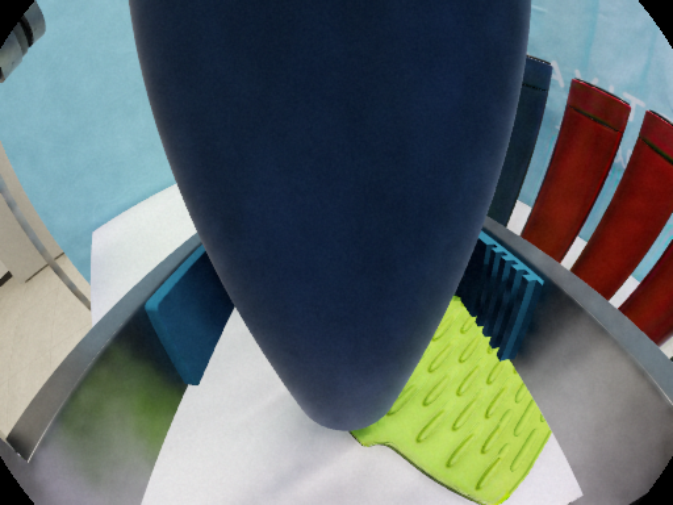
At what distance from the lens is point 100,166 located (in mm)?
337

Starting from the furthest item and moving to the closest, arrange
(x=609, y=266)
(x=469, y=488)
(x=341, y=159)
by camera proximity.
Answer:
1. (x=609, y=266)
2. (x=469, y=488)
3. (x=341, y=159)

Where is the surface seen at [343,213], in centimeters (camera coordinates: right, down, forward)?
(0.1, -0.4, 2.6)

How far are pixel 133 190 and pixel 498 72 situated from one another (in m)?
0.569

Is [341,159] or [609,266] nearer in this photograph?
[341,159]

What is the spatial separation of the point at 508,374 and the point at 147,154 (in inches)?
23.96

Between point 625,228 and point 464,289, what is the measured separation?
23.3 cm

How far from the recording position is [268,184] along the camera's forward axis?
0.024 meters

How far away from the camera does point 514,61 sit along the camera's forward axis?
0.063 ft

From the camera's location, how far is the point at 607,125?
0.121 metres

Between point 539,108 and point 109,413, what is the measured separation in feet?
1.019

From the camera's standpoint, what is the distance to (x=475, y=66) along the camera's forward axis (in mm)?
17

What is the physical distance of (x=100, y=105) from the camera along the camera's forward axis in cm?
28.2

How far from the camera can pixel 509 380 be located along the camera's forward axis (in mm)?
176

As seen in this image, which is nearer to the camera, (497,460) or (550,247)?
(497,460)

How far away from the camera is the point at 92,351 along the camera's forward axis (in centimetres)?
2.6

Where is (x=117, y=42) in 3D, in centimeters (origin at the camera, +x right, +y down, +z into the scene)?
(-35.4, -33.9, 23.8)
